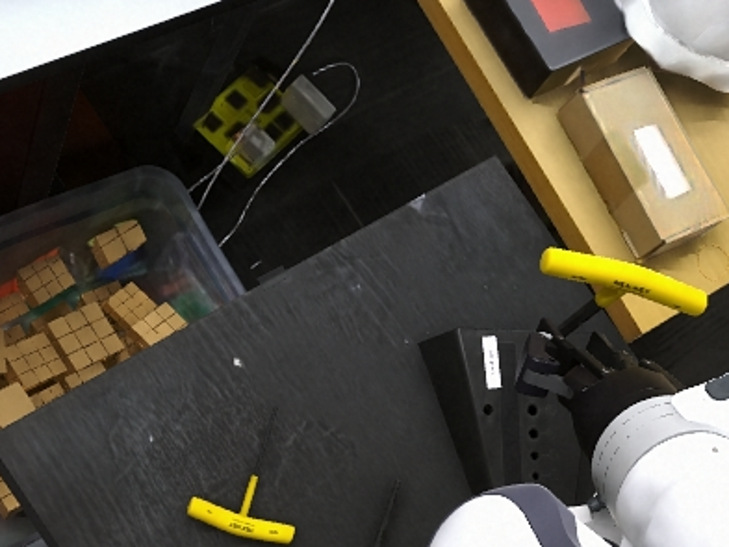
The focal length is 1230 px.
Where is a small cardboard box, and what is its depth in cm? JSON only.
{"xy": [666, 216], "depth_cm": 107.8}
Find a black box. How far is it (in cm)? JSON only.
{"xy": [562, 25], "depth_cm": 108.9}
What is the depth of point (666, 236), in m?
1.07
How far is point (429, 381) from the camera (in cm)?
100.3
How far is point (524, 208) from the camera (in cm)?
110.1
